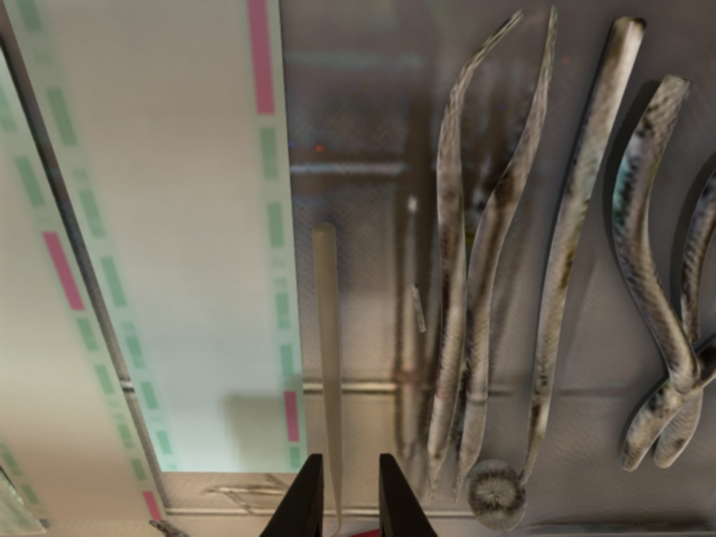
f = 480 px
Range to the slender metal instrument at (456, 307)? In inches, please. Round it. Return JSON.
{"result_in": 5}
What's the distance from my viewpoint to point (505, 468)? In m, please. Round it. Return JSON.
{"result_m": 0.15}
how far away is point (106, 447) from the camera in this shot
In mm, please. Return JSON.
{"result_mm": 154}
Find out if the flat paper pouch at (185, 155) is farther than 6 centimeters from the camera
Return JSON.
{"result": true}
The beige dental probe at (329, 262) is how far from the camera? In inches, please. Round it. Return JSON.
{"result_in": 4}
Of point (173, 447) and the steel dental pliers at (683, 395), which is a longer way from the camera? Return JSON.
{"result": "point (173, 447)"}
